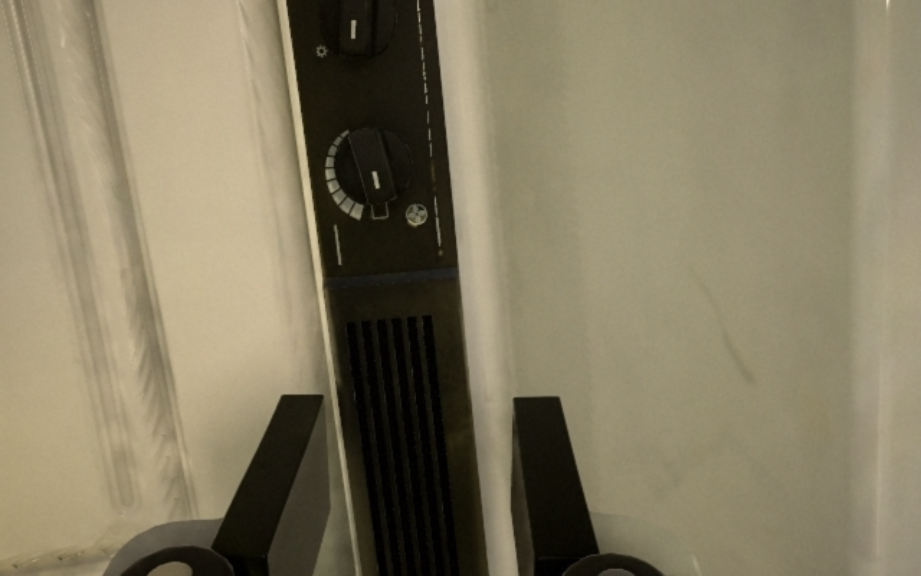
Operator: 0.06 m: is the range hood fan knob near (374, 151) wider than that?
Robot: no
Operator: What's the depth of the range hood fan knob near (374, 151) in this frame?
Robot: 0.256 m
